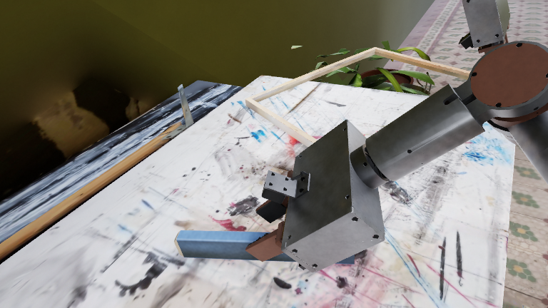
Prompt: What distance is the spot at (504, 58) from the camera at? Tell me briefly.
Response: I'd estimate 0.255 m.

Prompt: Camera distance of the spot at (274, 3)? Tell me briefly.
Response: Maybe 1.272 m.

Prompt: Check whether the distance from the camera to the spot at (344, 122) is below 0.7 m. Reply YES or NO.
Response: YES

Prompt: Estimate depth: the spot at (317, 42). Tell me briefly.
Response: 1.660 m, roughly.

